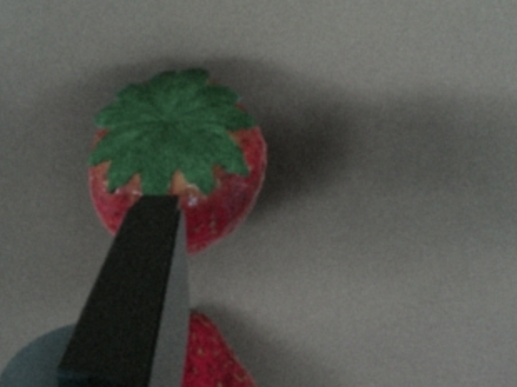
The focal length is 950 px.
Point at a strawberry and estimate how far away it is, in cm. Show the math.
Location: (189, 152)
Endpoints: (91, 149), (264, 169)
Apparent size = √((264 − 91)² + (169 − 149)²) = 174 px
True size ≈ 3.0 cm
Distance from the camera = focal length × true size / apparent size = 950 × 3.0 / 174 = 16.4 cm
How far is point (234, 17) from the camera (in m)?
0.179
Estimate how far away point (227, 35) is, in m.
0.180
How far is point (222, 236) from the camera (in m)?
0.165
